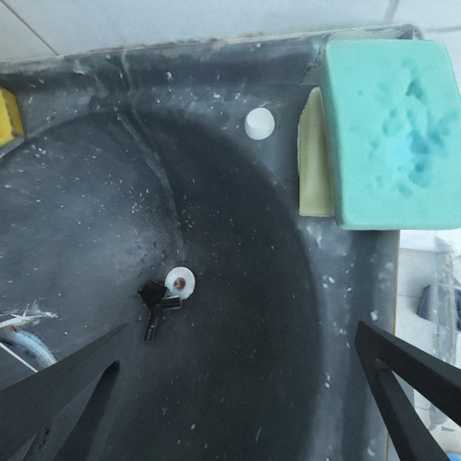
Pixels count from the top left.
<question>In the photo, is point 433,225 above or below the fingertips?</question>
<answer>above</answer>
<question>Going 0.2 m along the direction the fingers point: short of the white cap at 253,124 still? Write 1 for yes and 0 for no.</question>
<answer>0</answer>
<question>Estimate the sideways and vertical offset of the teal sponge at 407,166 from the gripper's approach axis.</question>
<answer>0.090 m to the right / 0.067 m up</answer>
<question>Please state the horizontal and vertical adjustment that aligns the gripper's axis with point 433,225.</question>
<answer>0.105 m to the right / 0.037 m up</answer>
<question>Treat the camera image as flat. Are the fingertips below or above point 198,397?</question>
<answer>above</answer>
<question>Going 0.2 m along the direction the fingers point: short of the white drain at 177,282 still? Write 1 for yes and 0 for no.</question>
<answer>1</answer>
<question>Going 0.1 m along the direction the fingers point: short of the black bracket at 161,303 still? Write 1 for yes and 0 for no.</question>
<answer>1</answer>
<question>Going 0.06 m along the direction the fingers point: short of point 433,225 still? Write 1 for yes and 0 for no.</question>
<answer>0</answer>
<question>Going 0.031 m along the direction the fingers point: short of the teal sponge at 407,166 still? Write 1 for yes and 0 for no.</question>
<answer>1</answer>
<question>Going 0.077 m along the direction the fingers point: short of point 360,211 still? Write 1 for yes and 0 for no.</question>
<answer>0</answer>
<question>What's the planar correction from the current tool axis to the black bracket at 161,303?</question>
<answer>0.130 m to the left / 0.180 m down</answer>
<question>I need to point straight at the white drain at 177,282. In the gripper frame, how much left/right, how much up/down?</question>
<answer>0.114 m to the left / 0.169 m down</answer>
